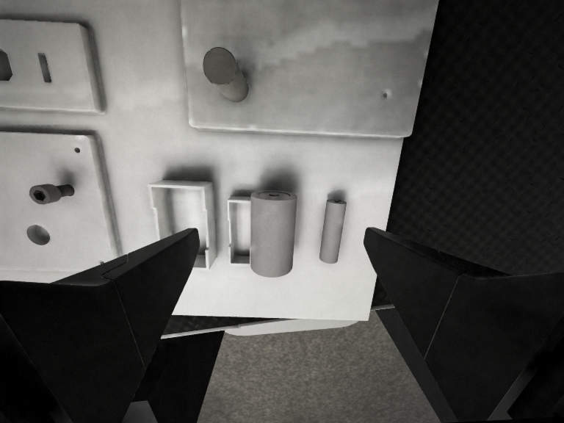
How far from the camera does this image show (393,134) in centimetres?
14.3

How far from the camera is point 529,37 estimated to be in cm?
14.5

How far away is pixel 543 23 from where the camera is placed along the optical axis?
14.3cm

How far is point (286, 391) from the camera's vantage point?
1.347 metres

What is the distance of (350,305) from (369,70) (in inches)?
7.40

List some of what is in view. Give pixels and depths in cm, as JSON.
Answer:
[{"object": "small dark grey bolt", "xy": [50, 191], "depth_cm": 14.0}, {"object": "grey cylinder peg", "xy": [233, 81], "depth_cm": 10.3}, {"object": "large grey cylinder", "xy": [280, 211], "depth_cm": 13.8}, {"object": "slim grey cylinder", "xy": [329, 240], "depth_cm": 16.3}]

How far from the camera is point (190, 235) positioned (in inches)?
3.79

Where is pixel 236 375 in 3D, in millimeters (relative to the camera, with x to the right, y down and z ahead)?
(-280, 1018, 1305)

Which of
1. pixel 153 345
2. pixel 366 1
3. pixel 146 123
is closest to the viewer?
pixel 153 345

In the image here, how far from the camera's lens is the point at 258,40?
0.417 ft

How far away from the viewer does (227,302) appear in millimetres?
195

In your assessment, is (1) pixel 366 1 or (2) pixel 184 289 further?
(2) pixel 184 289

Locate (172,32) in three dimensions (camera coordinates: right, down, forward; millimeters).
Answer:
(-71, -116, 137)

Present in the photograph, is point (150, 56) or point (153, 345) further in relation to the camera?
point (150, 56)

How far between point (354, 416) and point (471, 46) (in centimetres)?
199.5

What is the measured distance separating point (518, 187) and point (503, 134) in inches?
1.88

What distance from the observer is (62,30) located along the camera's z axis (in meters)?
0.130

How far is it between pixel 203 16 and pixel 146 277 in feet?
0.480
